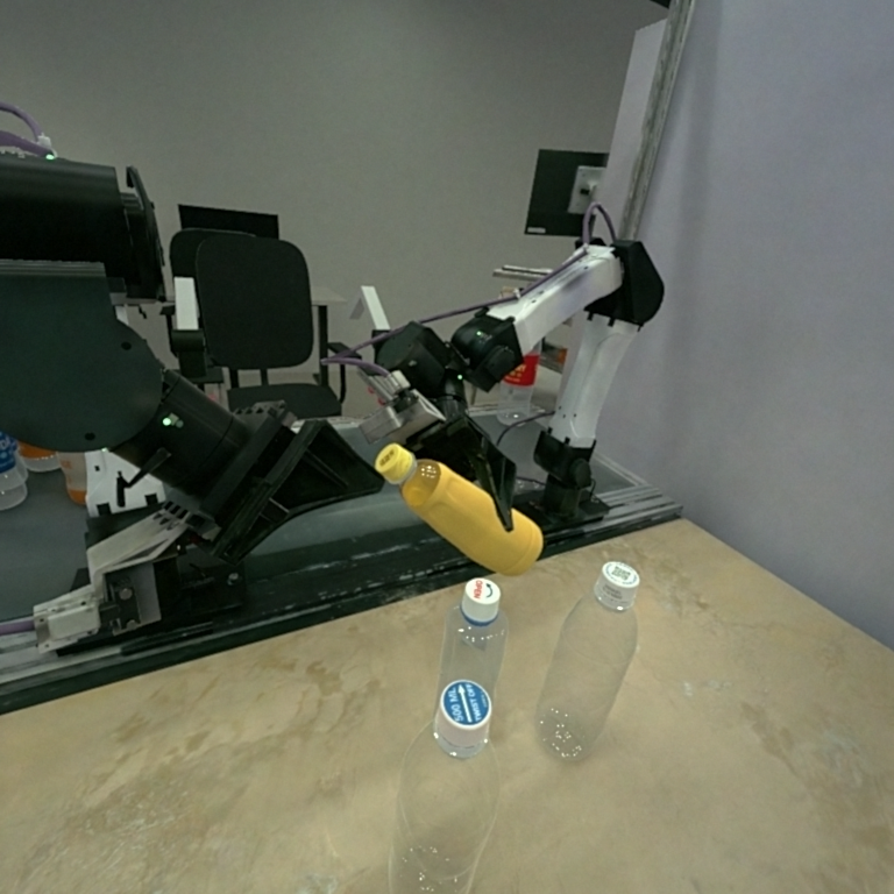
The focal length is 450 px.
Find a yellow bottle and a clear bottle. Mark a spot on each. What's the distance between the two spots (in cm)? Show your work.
Yellow bottle: pixel (483, 539), depth ≈ 44.9 cm
Clear bottle: pixel (427, 841), depth ≈ 25.4 cm
Gap across the image ≈ 14.0 cm
Depth gap = 44.9 − 25.4 = 19.5 cm
Straight-line distance = √(gap across the image² + depth gap²) = √(14.0² + 19.5²) = 24.0 cm
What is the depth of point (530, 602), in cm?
61.6
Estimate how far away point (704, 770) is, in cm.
43.6
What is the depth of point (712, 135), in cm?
77.0
